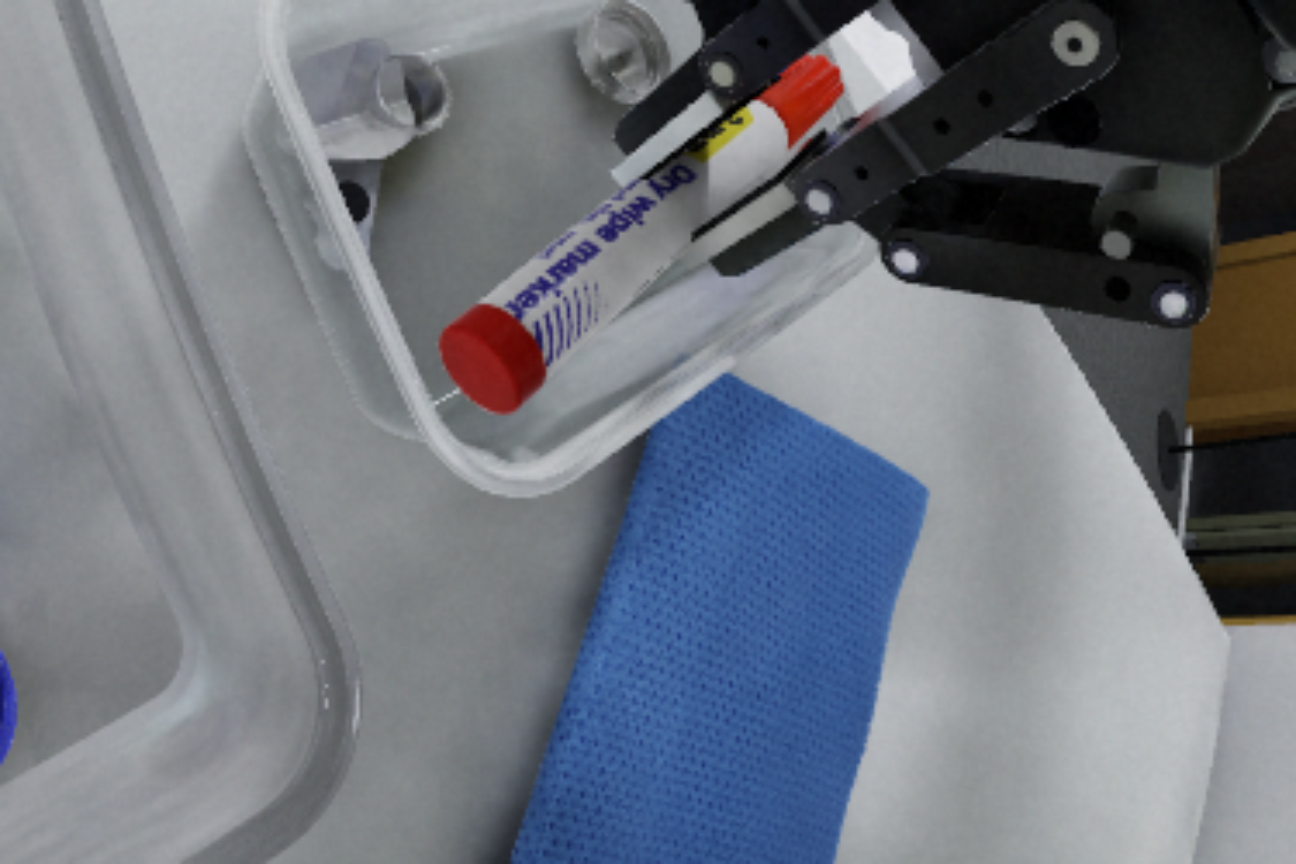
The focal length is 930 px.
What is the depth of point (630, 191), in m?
0.183
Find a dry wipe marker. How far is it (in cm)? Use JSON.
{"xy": [592, 281], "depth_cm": 16.7}
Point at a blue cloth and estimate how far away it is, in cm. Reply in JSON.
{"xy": [820, 537], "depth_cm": 27.2}
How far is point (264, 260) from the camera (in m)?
0.198
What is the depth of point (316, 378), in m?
0.203
